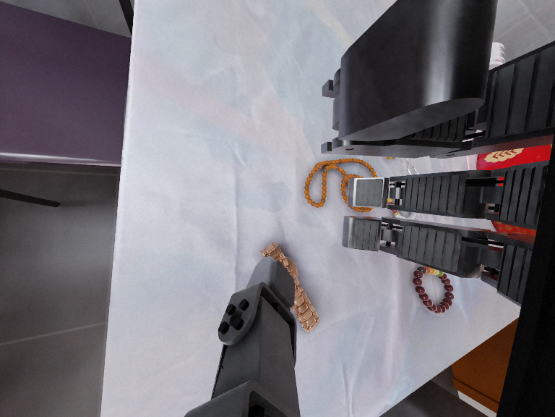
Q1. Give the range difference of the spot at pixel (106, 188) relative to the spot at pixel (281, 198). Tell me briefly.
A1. Approximately 54.3 cm.

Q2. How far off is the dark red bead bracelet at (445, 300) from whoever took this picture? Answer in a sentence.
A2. I'd estimate 23.9 cm.

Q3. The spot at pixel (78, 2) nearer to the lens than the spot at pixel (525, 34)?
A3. yes

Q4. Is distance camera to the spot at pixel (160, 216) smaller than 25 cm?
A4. yes

